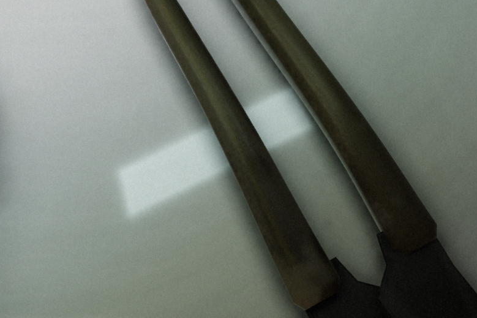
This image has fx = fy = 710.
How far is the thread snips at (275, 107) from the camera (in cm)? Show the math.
Actual size ≈ 1.8 cm
Edge pixels: (219, 143), (331, 73)
Apparent size = √((331 - 219)² + (143 - 73)²) = 132 px
Distance from the camera = focal length × actual size / apparent size = 710 × 1.8 / 132 = 9.7 cm
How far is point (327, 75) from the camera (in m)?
0.10
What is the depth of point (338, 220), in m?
0.10
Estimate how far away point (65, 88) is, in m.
0.10
